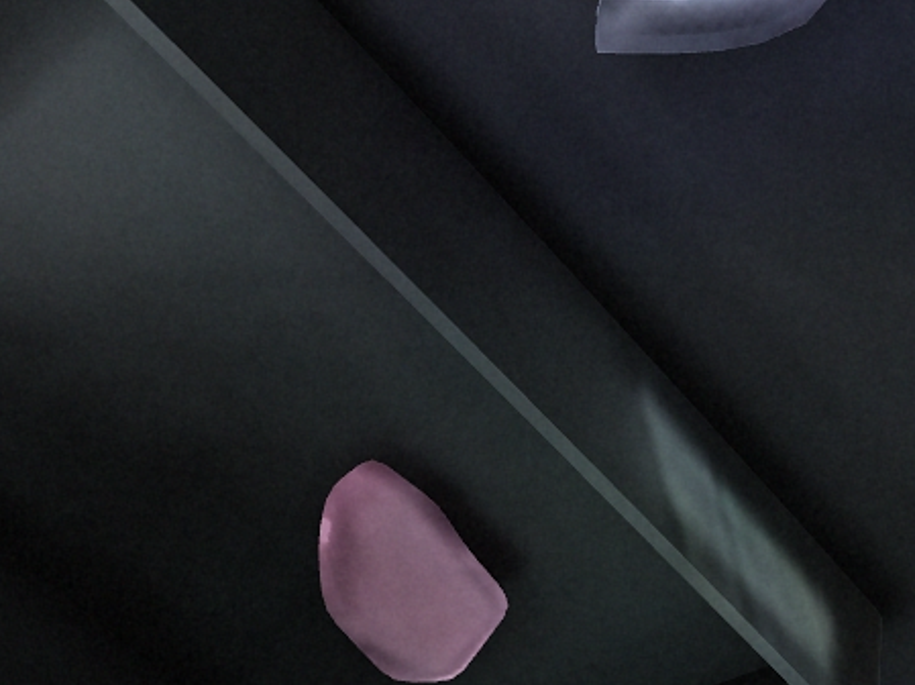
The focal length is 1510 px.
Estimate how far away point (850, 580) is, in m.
0.194
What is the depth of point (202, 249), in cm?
17.9
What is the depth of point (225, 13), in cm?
14.4
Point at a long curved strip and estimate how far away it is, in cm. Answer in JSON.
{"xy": [685, 13], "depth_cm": 12.2}
